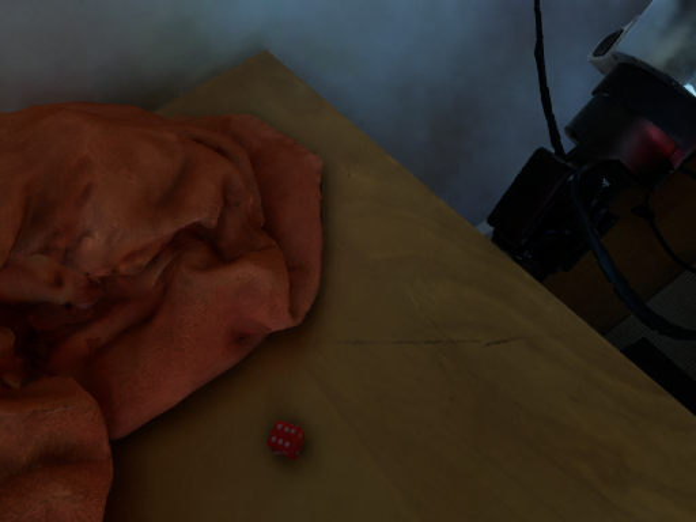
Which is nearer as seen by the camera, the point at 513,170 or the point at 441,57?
the point at 441,57

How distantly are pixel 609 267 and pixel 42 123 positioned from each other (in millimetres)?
335

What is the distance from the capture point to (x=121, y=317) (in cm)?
37.8

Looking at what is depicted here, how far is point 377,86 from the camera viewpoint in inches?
29.97

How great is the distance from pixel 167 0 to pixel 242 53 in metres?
0.095

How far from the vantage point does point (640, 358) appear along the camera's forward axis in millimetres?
1018

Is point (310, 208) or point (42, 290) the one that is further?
point (310, 208)

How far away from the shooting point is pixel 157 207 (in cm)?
36.1

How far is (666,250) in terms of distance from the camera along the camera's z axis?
1.241 meters

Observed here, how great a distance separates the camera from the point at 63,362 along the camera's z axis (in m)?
0.371

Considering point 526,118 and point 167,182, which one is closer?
point 167,182

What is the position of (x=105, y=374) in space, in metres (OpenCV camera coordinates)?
(-0.138, 0.065, 0.360)

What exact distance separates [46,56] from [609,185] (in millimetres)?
446

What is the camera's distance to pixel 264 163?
46.0 centimetres

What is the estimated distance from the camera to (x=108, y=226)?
0.334m

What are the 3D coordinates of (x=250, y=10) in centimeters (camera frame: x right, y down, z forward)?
(-9.1, -23.6, 59.5)

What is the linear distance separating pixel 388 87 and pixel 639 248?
758 mm
